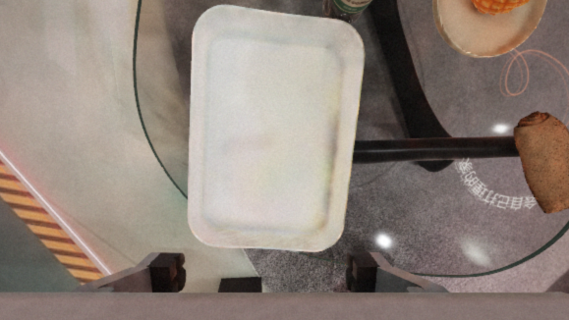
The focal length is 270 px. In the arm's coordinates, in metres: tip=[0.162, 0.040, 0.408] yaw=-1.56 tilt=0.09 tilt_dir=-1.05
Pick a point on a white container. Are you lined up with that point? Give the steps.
White container: at (303, 114)
Going straight down, the gripper lands at: (259, 178)
Gap right in the picture ≈ 0.078 m
Gap up in the picture ≈ 0.113 m
Picture right, in the arm's axes = (cos(yaw), sin(yaw)) = (cos(-1.56), sin(-1.56)) = (0.011, -1.000)
Picture up, in the arm's axes = (-sin(yaw), cos(yaw)) = (1.000, 0.011)
Move = gap right × picture right + gap up × picture up = 0.078 × (0.011, -1.000) + 0.113 × (1.000, 0.011) = (0.114, -0.077) m
Goal = tip + move = (0.162, 0.040) + (0.114, -0.077) = (0.276, -0.037) m
Length of the move = √(0.114² + (-0.077)²) = 0.138 m
Lined up (within 0.02 m)? 0.138 ≥ 0.02, so no
